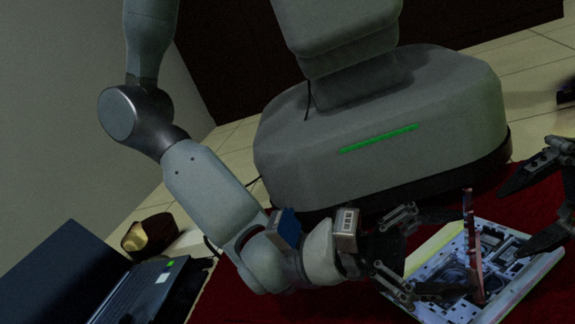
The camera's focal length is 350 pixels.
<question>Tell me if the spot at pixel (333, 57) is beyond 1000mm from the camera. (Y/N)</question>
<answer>N</answer>
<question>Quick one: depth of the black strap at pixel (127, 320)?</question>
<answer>Looks like 804mm.</answer>
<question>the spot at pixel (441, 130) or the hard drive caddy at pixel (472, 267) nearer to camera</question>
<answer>Closer: the hard drive caddy at pixel (472, 267)</answer>
